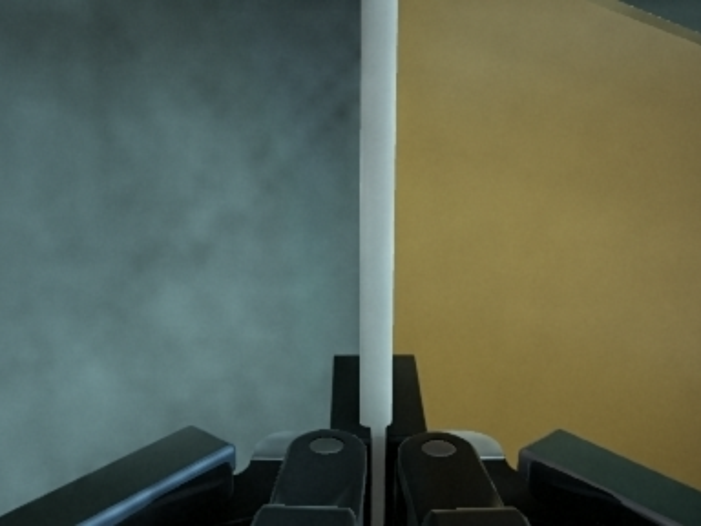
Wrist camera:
<question>How far is the spot at pixel (490, 174) from where the picture was taken?</question>
<answer>About 21.1 inches from the camera.</answer>
<question>Tell me how far it is between the spot at pixel (28, 125) and the spot at pixel (429, 517).</question>
<answer>Roughly 9.4 inches in a straight line.</answer>
<question>The spot at pixel (559, 442) is how far from the spot at pixel (55, 340)?</question>
<answer>My estimate is 9.2 inches.</answer>
<question>Camera-to-spot at pixel (265, 39) range?</question>
<answer>It's about 10.3 inches away.</answer>
<question>Can you tell if the spot at pixel (557, 139) is more than 50 inches away from the camera?</question>
<answer>no</answer>
<question>What's farther from the viewpoint: the spot at pixel (429, 517) or the spot at pixel (559, 442)?</question>
<answer>The spot at pixel (559, 442), it's more distant.</answer>
<question>Depth of the spot at pixel (55, 340) from the viewer?</question>
<answer>I'd say 11.7 inches.</answer>
